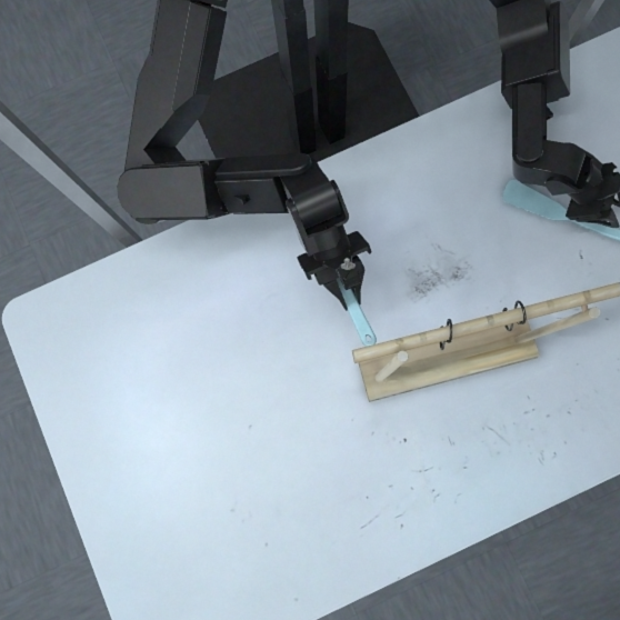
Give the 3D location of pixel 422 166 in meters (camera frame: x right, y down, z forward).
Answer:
(0.230, -0.293, 1.274)

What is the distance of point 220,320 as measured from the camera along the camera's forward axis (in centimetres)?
123.1

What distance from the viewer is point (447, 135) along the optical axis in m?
1.284

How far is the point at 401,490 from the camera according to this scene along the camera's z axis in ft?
3.800

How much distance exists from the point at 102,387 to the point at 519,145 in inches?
34.91

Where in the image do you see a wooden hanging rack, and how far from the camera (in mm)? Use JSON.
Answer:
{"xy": [406, 369], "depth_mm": 1182}

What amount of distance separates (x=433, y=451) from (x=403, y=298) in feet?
0.983

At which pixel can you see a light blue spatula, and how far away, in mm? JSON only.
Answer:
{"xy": [536, 199], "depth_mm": 1240}

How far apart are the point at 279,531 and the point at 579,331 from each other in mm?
688

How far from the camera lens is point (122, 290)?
4.102 ft

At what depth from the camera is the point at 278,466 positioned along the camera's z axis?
1175mm

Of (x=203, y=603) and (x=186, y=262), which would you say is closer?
(x=203, y=603)

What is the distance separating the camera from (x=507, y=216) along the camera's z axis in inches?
49.13

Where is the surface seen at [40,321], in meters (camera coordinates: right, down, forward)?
(-0.536, 0.023, 1.245)

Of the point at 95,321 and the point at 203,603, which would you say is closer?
the point at 203,603

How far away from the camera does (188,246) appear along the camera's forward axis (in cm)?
126.2

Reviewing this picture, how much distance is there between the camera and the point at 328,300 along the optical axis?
4.037ft

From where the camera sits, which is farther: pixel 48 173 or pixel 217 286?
pixel 217 286

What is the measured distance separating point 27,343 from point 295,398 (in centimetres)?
54.3
